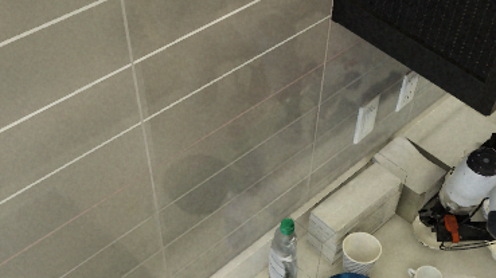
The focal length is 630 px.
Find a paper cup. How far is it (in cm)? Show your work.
Pixel: (359, 247)
Edge pixels: (362, 232), (362, 273)
Size in pixels = 273 - 232 = 41 px
Real size ≈ 9.6 cm
Depth = focal length * real size / size in pixels = 630 * 9.6 / 41 = 147.5 cm
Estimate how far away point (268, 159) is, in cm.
123.3
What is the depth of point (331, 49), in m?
1.169
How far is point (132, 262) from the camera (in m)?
1.085
